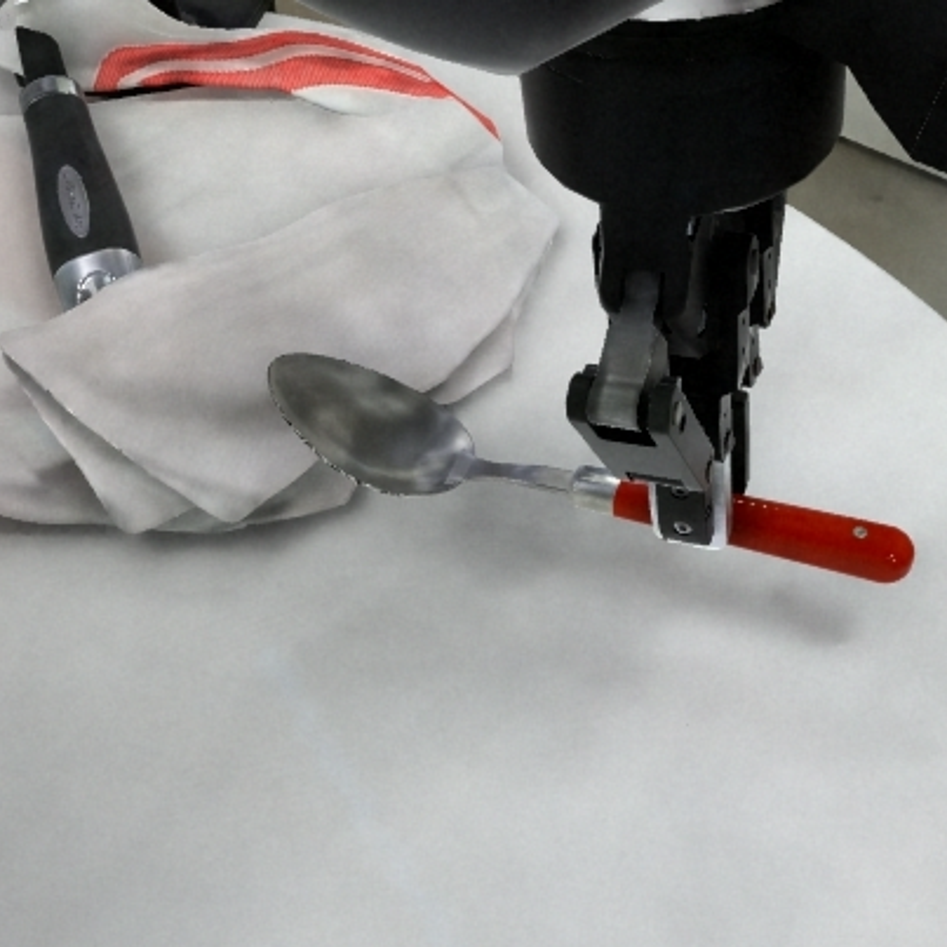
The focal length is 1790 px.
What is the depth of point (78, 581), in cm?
53.4
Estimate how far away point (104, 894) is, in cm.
46.3
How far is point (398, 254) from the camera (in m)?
0.613
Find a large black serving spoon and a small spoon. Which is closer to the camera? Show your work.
Large black serving spoon: at (50, 99), depth ≈ 64.5 cm
Small spoon: at (381, 424), depth ≈ 53.4 cm
Compare the depths: 53.4 < 64.5
Closer to the camera: small spoon
